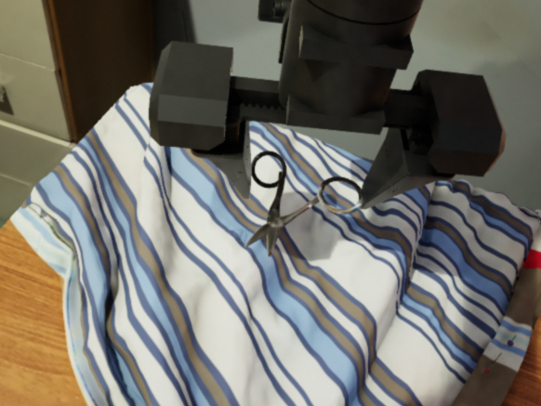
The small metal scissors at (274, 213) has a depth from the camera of 32.8 centimetres.
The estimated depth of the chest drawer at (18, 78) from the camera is 95.6 centimetres.
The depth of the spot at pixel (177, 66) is 26.0 centimetres.
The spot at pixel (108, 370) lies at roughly 33.5 centimetres from the camera.
